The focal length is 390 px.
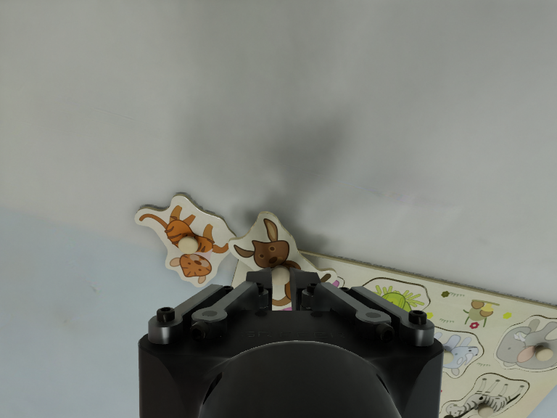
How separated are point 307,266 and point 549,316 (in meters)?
0.203

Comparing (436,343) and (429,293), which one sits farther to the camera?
(429,293)

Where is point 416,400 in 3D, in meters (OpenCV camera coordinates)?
(0.038, 0.053, 0.107)

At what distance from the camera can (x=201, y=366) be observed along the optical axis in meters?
0.104

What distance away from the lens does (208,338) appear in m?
0.117

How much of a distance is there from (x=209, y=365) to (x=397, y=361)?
5.2cm

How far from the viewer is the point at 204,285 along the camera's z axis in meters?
0.278

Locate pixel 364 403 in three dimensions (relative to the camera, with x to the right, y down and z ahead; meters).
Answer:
(0.016, 0.036, 0.072)

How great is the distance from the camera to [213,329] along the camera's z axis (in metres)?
0.117

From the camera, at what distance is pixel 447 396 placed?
33.6cm

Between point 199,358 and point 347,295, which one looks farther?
point 347,295

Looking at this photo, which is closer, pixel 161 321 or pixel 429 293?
pixel 161 321

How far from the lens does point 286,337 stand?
0.396 feet

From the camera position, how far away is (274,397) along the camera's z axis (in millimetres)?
71

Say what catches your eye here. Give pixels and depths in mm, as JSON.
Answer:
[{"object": "wooden puzzle board", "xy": [453, 305], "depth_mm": 288}]

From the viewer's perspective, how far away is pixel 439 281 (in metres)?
0.282

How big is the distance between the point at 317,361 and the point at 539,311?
28.7cm

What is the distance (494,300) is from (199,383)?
261 mm
